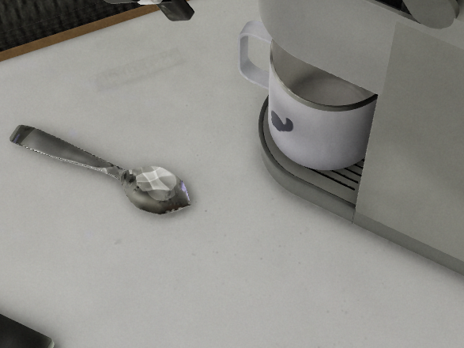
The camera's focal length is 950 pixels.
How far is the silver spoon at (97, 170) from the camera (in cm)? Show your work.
Physical span: about 15.5 cm
Edge pixels: (11, 142), (190, 201)
Apparent span = sqrt((190 - 11)^2 + (201 - 142)^2) = 188 px
Distance = focal length * physical span / apparent span = 950 * 15.5 / 188 = 78.3 cm
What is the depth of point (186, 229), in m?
0.729
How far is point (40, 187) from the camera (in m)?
0.746
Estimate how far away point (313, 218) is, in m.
0.735
